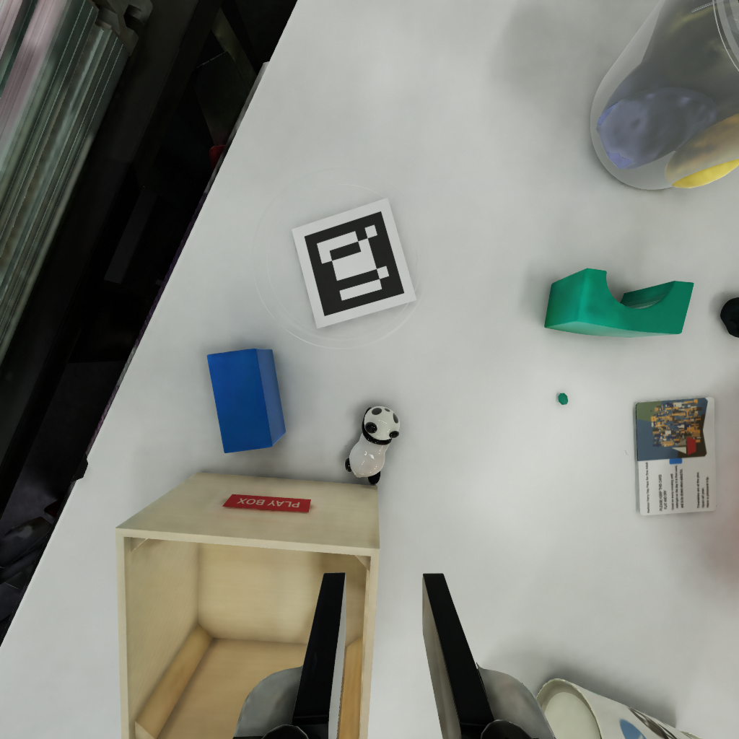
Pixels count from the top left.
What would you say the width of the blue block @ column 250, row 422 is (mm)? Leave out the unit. 39
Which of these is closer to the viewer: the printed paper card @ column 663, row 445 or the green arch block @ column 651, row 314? green arch block
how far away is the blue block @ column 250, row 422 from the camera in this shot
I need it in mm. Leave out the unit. 163
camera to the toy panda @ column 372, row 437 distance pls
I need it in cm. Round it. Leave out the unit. 18
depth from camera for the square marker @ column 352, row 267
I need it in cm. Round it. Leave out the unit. 18
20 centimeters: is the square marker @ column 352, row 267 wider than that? nope
